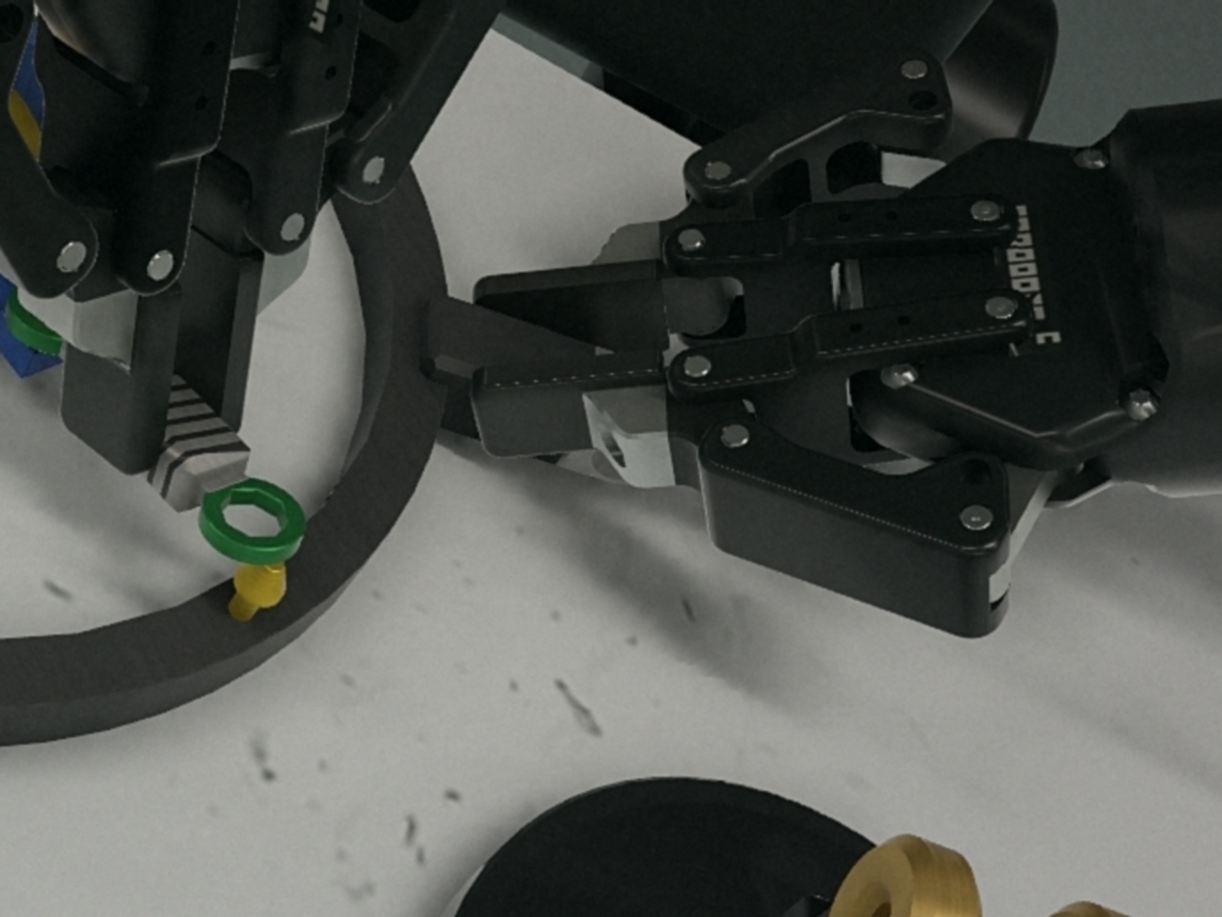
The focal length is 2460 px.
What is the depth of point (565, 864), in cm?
42.6
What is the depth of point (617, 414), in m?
0.469
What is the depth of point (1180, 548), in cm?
58.1
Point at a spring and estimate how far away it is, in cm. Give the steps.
Position in the image: (189, 459)
Opposite edges: (183, 511), (248, 447)
Size in pixels = sqrt((248 - 183)^2 + (511 - 447)^2) = 91 px
True size: about 1.6 cm
Distance = focal length * true size / size in pixels = 2460 * 1.6 / 91 = 43.3 cm
